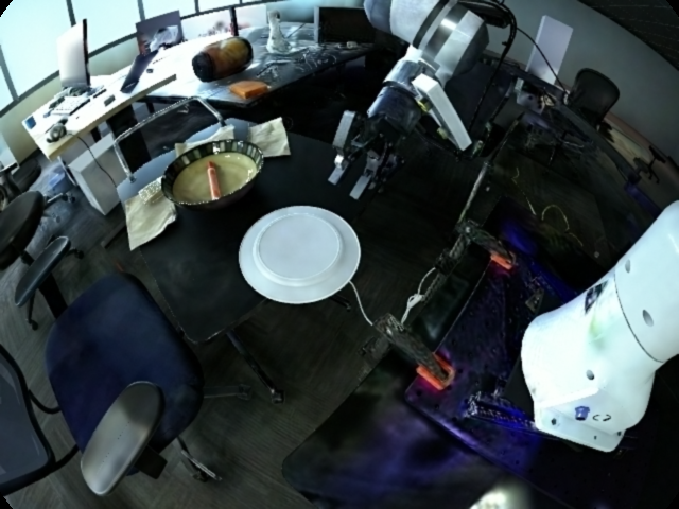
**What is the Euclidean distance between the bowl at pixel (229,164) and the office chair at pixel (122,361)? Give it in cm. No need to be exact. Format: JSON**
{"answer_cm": 54}

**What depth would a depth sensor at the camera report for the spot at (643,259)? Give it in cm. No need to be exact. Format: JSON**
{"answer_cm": 13}

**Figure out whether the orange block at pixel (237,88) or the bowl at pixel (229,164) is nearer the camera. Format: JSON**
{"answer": "bowl"}

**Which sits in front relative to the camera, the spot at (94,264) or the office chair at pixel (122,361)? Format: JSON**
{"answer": "office chair at pixel (122,361)"}

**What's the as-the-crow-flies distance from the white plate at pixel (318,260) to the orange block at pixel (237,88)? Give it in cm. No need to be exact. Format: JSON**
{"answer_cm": 117}

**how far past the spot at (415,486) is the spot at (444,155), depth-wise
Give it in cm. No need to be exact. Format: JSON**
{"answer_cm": 172}

